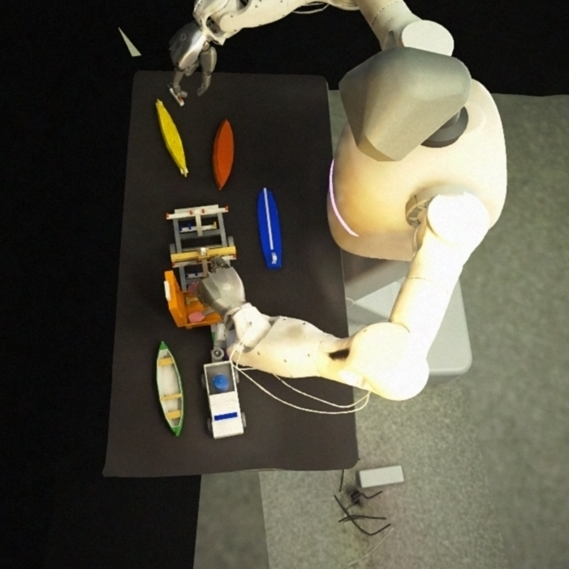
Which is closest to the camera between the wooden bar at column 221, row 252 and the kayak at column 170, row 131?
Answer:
wooden bar
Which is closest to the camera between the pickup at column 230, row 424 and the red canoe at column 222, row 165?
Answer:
pickup
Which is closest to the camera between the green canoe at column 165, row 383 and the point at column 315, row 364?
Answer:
point at column 315, row 364
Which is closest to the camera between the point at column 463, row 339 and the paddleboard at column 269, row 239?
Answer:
paddleboard at column 269, row 239
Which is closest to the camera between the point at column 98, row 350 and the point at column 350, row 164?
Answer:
point at column 350, row 164
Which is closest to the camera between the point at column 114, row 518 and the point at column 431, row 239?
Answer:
point at column 431, row 239
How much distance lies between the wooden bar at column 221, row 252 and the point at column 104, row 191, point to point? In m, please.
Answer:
1.28
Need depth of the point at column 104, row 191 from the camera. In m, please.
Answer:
2.45
